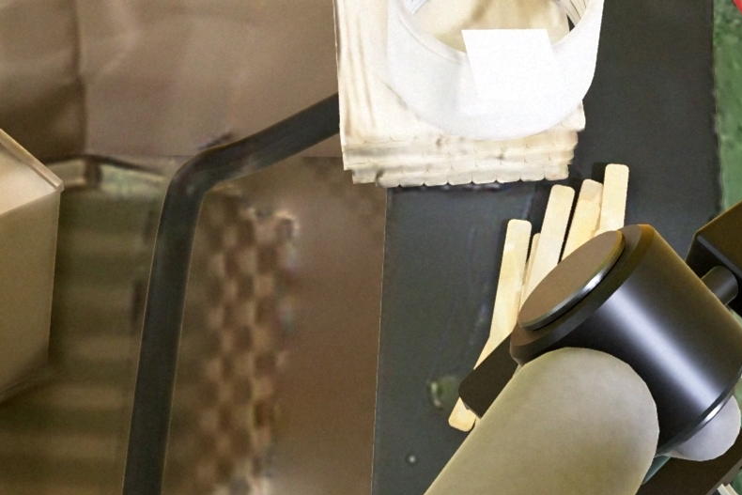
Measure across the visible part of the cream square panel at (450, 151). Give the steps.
Physical size ≈ 11.0 cm
Opposite edges: (343, 160), (577, 141)
Size in pixels = √((577 − 343)² + (160 − 141)²) = 235 px
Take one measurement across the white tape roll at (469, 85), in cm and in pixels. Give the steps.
Physical size ≈ 9.5 cm
Opposite edges: (390, 70), (594, 70)
Size in pixels = 594 − 390 = 204 px
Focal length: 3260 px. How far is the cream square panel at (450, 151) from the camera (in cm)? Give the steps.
Depth = focal length × physical size / size in pixels = 3260 × 11.0 / 235 = 152.6 cm
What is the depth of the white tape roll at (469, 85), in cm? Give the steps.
Depth = focal length × physical size / size in pixels = 3260 × 9.5 / 204 = 151.8 cm
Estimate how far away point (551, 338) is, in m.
1.06
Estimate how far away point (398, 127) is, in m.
1.52
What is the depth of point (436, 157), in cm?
152.2
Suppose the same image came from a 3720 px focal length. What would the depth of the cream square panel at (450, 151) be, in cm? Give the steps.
Depth = focal length × physical size / size in pixels = 3720 × 11.0 / 235 = 174.1 cm
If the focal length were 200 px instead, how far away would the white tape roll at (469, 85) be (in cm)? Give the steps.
Depth = focal length × physical size / size in pixels = 200 × 9.5 / 204 = 9.3 cm
